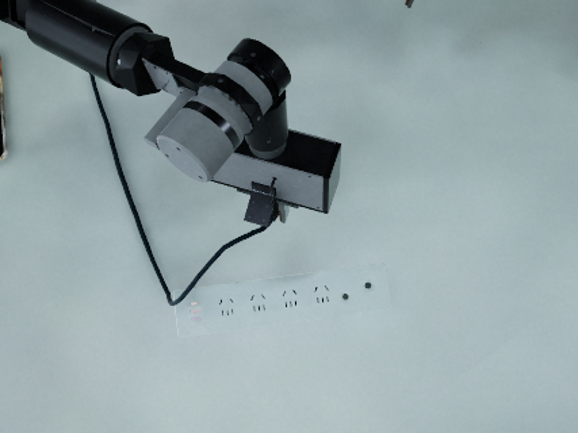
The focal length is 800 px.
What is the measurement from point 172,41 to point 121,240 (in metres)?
0.275

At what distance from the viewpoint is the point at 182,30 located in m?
1.067

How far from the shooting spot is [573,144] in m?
1.057

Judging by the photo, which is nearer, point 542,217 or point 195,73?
point 195,73

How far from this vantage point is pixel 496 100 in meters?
1.061

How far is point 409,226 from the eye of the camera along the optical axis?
1045mm

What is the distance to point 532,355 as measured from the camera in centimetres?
103.0

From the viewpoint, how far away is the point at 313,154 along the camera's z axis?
79.0cm

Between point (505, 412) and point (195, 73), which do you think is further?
point (505, 412)

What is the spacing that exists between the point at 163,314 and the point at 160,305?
0.042ft

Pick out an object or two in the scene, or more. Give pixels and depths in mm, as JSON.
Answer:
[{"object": "white power strip", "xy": [326, 284], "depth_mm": 1034}]

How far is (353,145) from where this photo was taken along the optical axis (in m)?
1.054

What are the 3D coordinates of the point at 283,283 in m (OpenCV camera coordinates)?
(-0.007, 0.087, 1.034)

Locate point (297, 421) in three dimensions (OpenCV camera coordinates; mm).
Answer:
(10, 263, 1020)

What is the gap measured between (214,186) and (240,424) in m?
0.310

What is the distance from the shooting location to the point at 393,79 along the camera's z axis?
1.063 meters

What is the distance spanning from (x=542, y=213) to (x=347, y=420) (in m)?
0.370

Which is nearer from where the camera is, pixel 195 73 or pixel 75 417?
pixel 195 73
